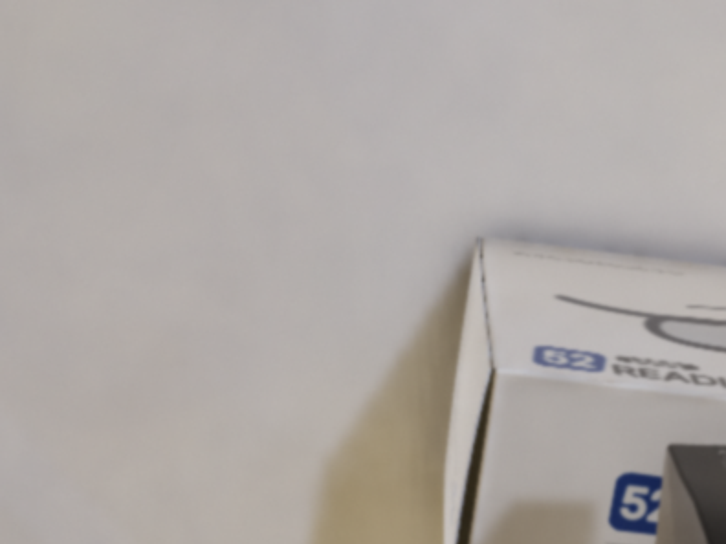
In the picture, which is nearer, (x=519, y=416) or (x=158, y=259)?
(x=519, y=416)

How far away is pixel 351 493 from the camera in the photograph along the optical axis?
11.80 inches

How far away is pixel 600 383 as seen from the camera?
205 millimetres

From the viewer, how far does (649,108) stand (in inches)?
10.72

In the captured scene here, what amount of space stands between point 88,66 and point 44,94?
0.011 meters

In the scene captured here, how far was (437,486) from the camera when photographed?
0.977 ft

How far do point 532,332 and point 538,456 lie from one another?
0.077ft

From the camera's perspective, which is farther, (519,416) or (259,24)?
(259,24)

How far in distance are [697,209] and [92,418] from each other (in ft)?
0.440

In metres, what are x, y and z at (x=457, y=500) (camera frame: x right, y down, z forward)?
(0.015, 0.037, 0.219)

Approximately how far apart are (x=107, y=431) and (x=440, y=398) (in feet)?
0.237

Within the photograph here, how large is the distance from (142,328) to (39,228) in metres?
0.029

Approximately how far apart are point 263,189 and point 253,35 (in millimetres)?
30

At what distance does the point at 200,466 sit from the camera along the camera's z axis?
300 millimetres

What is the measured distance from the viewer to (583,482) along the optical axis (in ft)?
0.688

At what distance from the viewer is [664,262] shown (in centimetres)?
27.6

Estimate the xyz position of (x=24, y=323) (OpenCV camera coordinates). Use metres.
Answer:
(-0.071, 0.011, 0.294)

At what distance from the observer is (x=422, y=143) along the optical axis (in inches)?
10.91

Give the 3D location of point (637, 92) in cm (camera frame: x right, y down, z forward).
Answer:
(5.3, -3.5, 27.1)

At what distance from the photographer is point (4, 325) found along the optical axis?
11.57 inches
